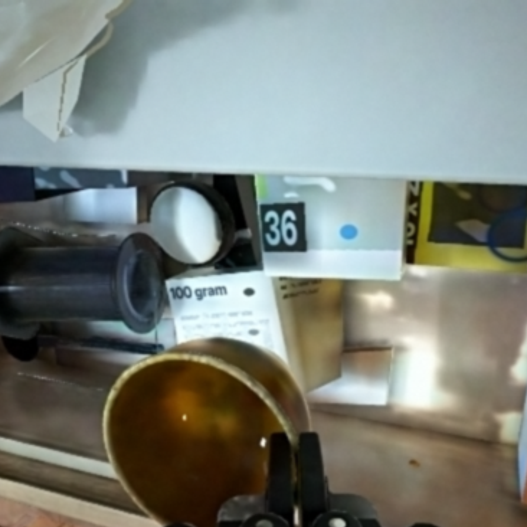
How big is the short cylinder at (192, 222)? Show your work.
True size ~ 6.6 cm
Edge pixels: (172, 182), (213, 263)
Size in pixels = sqrt((213 - 172)**2 + (263 - 182)**2) = 91 px
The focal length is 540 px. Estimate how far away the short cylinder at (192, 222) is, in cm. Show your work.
Depth = focal length * true size / size in pixels = 540 * 6.6 / 91 = 39.2 cm
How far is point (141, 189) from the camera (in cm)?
45.8
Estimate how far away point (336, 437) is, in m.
0.431
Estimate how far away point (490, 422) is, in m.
0.420
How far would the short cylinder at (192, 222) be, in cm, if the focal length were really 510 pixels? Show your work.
Depth = focal length * true size / size in pixels = 510 * 6.6 / 91 = 37.0 cm
